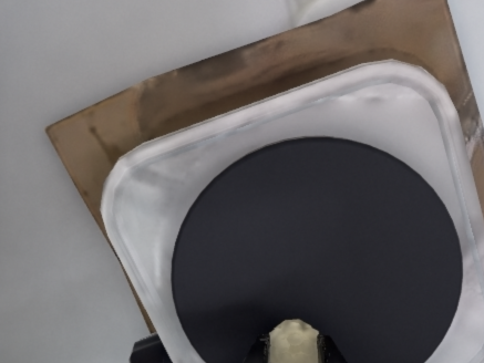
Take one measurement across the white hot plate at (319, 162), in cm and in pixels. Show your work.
Real size ≈ 13.3 cm
Opposite edges: (137, 292), (481, 209)
Apparent size = sqrt((481 - 137)^2 + (292 - 209)^2) = 354 px
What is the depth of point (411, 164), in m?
0.136
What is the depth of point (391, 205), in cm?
12.7
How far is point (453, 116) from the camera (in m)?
0.130
